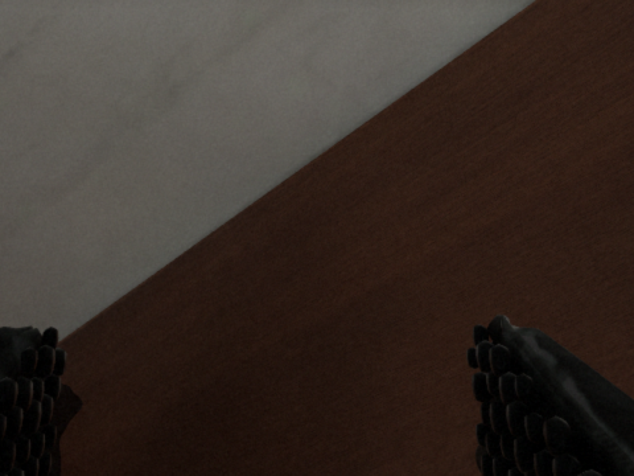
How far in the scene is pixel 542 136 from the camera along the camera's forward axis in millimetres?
457

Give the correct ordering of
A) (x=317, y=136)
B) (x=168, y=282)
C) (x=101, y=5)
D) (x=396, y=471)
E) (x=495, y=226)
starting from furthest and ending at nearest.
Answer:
(x=168, y=282) → (x=317, y=136) → (x=101, y=5) → (x=495, y=226) → (x=396, y=471)

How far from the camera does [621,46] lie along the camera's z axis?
0.448 m

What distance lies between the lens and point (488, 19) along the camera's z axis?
0.523 m

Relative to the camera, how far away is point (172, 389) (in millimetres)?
593

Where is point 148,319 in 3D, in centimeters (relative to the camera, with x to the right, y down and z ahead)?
(-14.8, 7.1, 66.6)

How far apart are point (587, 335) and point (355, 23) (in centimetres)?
25.8

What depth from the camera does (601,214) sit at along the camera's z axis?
0.404 m

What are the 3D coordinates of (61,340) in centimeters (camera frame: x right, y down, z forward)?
(-25.8, 10.3, 76.3)

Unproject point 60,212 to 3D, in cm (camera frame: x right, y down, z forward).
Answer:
(-21.3, -2.1, 62.6)

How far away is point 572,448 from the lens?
64mm

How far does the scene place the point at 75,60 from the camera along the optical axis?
1.697 ft

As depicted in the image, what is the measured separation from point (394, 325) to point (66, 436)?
1.173ft

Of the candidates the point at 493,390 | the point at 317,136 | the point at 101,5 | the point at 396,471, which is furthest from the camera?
the point at 317,136

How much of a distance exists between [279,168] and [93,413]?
0.268 m

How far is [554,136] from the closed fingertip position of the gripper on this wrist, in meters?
0.397

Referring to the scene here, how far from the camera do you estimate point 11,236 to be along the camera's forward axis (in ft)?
2.109

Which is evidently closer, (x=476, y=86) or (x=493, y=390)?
(x=493, y=390)

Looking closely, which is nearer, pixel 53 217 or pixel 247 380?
pixel 247 380

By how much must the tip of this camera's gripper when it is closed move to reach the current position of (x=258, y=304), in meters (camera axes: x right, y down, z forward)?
(-0.038, 0.035, 0.480)

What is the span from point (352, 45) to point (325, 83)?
3.6 cm

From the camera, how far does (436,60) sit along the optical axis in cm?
54.5

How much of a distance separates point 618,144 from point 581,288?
0.276ft

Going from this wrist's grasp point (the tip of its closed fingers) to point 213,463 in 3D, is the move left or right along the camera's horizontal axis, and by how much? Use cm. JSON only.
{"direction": "left", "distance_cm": 6.5}

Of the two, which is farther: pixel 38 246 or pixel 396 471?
pixel 38 246

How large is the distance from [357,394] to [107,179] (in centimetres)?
27.6

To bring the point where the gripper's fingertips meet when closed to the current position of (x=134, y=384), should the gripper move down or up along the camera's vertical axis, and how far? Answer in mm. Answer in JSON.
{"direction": "down", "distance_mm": 107}
